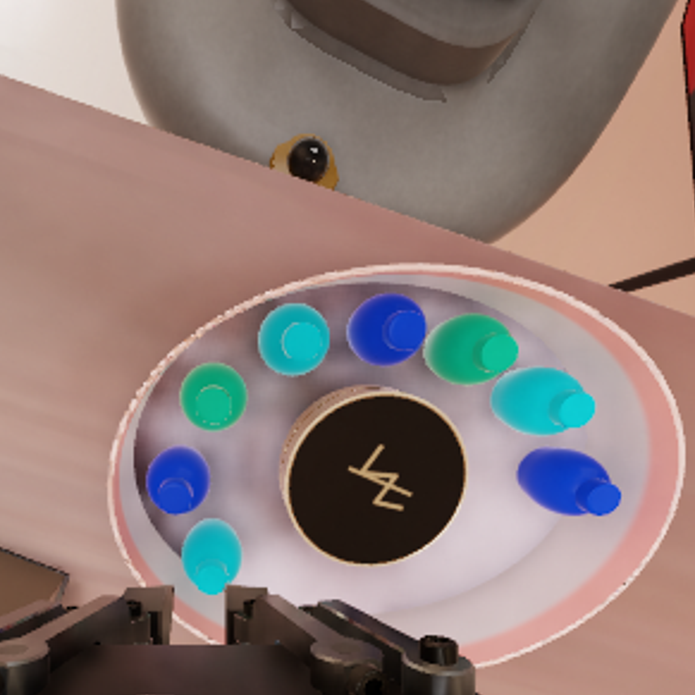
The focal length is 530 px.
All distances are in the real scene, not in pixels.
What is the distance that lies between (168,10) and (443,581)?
0.590 meters

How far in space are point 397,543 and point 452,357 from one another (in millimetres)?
76

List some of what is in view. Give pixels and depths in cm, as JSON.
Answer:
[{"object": "round container", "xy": [385, 493], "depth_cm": 21.4}]

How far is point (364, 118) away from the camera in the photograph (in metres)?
0.635

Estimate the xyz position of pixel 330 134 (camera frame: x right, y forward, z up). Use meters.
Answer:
(-0.032, 0.629, 0.196)

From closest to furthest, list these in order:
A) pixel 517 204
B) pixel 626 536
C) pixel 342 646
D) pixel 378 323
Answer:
1. pixel 342 646
2. pixel 378 323
3. pixel 626 536
4. pixel 517 204

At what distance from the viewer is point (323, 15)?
23.35 inches

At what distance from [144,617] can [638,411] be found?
0.198 meters

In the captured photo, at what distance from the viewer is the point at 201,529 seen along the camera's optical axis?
8.10 inches

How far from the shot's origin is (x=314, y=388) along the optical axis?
233mm

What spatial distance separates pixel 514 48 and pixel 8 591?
0.670 m

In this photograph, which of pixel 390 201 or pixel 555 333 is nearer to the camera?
pixel 555 333

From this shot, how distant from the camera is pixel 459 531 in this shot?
0.252 metres

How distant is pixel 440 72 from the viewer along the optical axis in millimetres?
621

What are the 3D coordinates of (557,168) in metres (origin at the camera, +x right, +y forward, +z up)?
(0.201, 0.705, 0.162)

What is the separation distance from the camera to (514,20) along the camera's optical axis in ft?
1.931

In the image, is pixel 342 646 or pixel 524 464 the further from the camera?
pixel 524 464

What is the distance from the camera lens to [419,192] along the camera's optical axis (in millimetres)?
656
